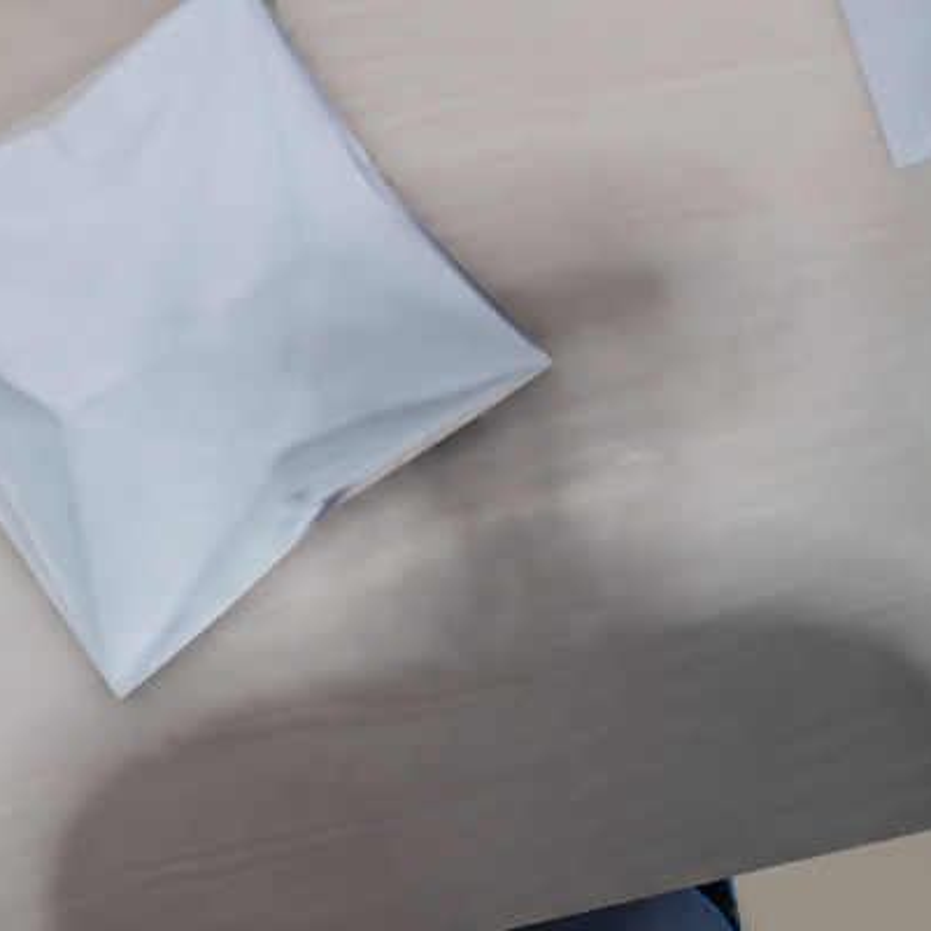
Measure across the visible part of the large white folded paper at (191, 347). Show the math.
True size ~ 18.7 cm
Opposite edges: (17, 123), (318, 510)
Size in the image = sqrt((318 - 17)**2 + (510 - 123)**2) = 490 px
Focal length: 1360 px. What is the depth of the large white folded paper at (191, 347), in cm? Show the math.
Distance = focal length * true size / size in the image = 1360 * 18.7 / 490 = 51.9 cm
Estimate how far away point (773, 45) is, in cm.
60.2
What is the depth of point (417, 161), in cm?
57.6
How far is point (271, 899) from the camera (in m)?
0.510
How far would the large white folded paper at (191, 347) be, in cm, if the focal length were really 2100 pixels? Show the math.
Distance = focal length * true size / size in the image = 2100 * 18.7 / 490 = 80.1 cm
